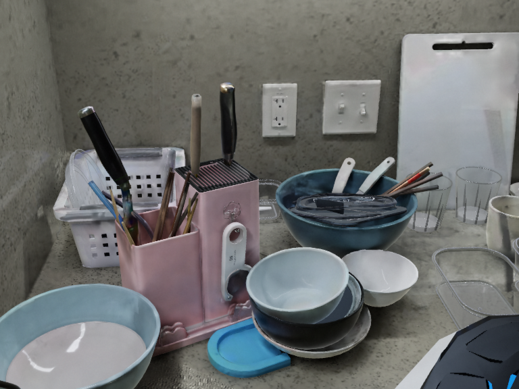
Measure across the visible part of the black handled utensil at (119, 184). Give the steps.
Physical span ≈ 19.3 cm
Edge pixels: (86, 106), (138, 228)
Apparent span = sqrt((138 - 86)^2 + (228 - 106)^2) = 133 px
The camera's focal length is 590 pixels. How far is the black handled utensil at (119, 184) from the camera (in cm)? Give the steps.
Depth = focal length * physical span / apparent span = 590 * 19.3 / 133 = 85.6 cm
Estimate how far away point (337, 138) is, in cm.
127.6
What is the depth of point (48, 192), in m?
1.113
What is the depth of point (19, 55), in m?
0.974
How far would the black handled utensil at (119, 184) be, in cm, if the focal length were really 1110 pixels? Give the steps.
Depth = focal length * physical span / apparent span = 1110 * 19.3 / 133 = 161.1 cm
